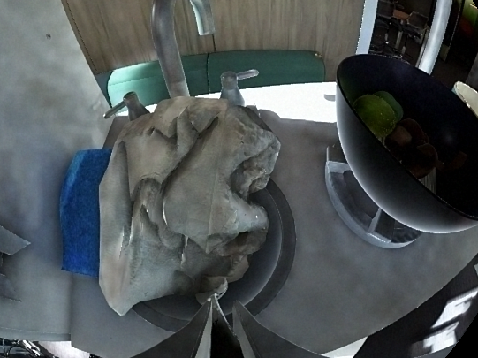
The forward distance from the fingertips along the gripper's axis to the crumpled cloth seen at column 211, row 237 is 0.06 metres.
